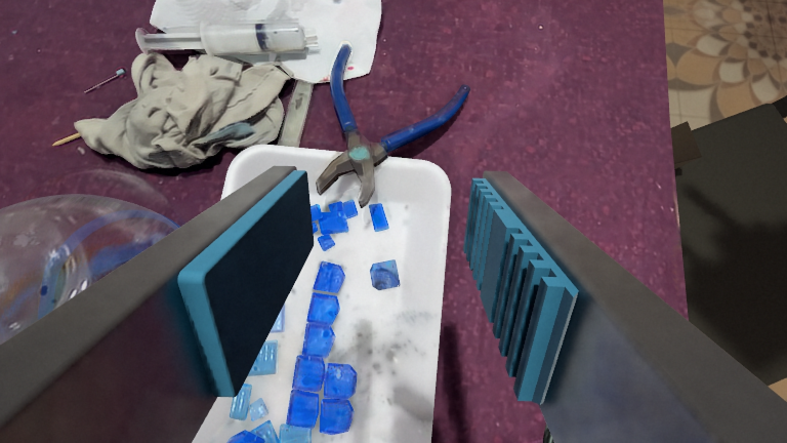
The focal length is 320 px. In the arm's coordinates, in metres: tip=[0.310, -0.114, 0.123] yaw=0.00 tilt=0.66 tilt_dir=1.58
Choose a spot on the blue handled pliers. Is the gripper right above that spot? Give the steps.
Blue handled pliers: pixel (357, 146)
Going straight down, the gripper lands at: (393, 264)
Offset right in the image ≈ -0.027 m
Offset up in the image ≈ 0.078 m
Image right, in the arm's axes = (cos(yaw), sin(yaw)) = (cos(0.00), sin(0.00)) = (1.000, 0.000)
Image up, in the arm's axes = (-sin(yaw), cos(yaw)) = (0.000, 1.000)
Move = offset right × image right + offset up × image up = -0.027 × (1.000, 0.000) + 0.078 × (0.000, 1.000) = (-0.027, 0.078) m
New position = tip + move = (0.310, -0.114) + (-0.027, 0.078) = (0.283, -0.036) m
Length of the move = √((-0.027)² + 0.078²) = 0.083 m
Lined up (within 0.02 m)? 0.083 ≥ 0.02, so no
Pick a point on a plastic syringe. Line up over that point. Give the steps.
Plastic syringe: pixel (242, 38)
Going straight down, the gripper lands at: (393, 264)
Offset right in the image ≈ -0.122 m
Offset up in the image ≈ 0.171 m
Image right, in the arm's axes = (cos(yaw), sin(yaw)) = (cos(0.00), sin(0.00)) = (1.000, 0.000)
Image up, in the arm's axes = (-sin(yaw), cos(yaw)) = (0.000, 1.000)
Move = offset right × image right + offset up × image up = -0.122 × (1.000, 0.000) + 0.171 × (0.000, 1.000) = (-0.122, 0.171) m
New position = tip + move = (0.310, -0.114) + (-0.122, 0.171) = (0.188, 0.057) m
Length of the move = √((-0.122)² + 0.171²) = 0.210 m
Lined up before moving (within 0.02 m)? 0.210 ≥ 0.02, so no
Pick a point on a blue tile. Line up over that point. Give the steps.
Blue tile: pixel (313, 340)
Going straight down, the gripper lands at: (393, 264)
Offset right in the image ≈ -0.052 m
Offset up in the image ≈ -0.052 m
Image right, in the arm's axes = (cos(yaw), sin(yaw)) = (cos(0.00), sin(0.00)) = (1.000, 0.000)
Image up, in the arm's axes = (-sin(yaw), cos(yaw)) = (0.000, 1.000)
Move = offset right × image right + offset up × image up = -0.052 × (1.000, 0.000) + (-0.052) × (0.000, 1.000) = (-0.052, -0.052) m
New position = tip + move = (0.310, -0.114) + (-0.052, -0.052) = (0.258, -0.166) m
Length of the move = √((-0.052)² + (-0.052)²) = 0.074 m
Lined up before moving (within 0.02 m)? 0.074 ≥ 0.02, so no
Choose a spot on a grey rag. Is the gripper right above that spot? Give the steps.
Grey rag: pixel (211, 93)
Going straight down, the gripper lands at: (393, 264)
Offset right in the image ≈ -0.136 m
Offset up in the image ≈ 0.119 m
Image right, in the arm's axes = (cos(yaw), sin(yaw)) = (cos(0.00), sin(0.00)) = (1.000, 0.000)
Image up, in the arm's axes = (-sin(yaw), cos(yaw)) = (0.000, 1.000)
Move = offset right × image right + offset up × image up = -0.136 × (1.000, 0.000) + 0.119 × (0.000, 1.000) = (-0.136, 0.119) m
New position = tip + move = (0.310, -0.114) + (-0.136, 0.119) = (0.174, 0.005) m
Length of the move = √((-0.136)² + 0.119²) = 0.181 m
Lined up (within 0.02 m)? 0.181 ≥ 0.02, so no
